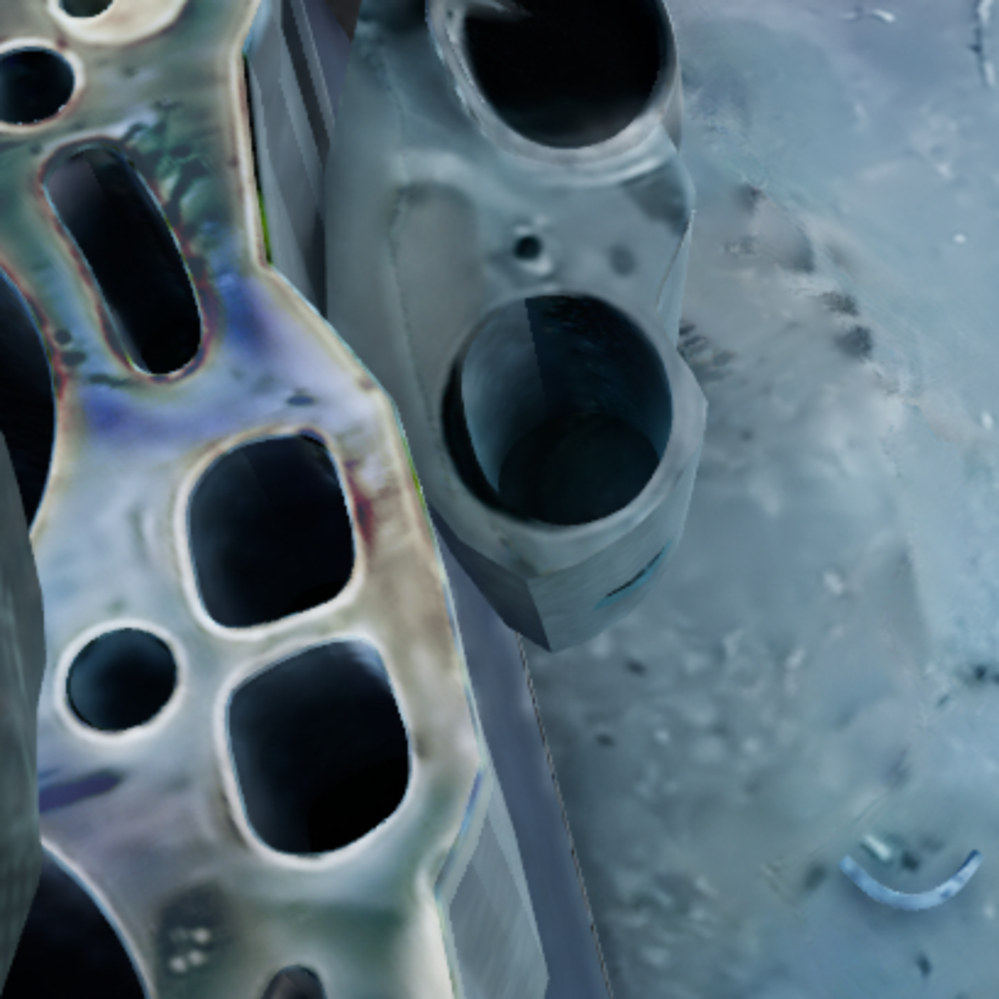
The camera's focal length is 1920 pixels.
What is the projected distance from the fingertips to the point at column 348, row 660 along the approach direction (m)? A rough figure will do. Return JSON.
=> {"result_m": 0.10}
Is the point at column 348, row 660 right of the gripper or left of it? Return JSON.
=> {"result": "left"}
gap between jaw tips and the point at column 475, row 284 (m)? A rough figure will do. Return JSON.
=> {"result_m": 0.22}
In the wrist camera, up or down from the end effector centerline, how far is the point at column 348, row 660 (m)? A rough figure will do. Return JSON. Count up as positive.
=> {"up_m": -0.09}
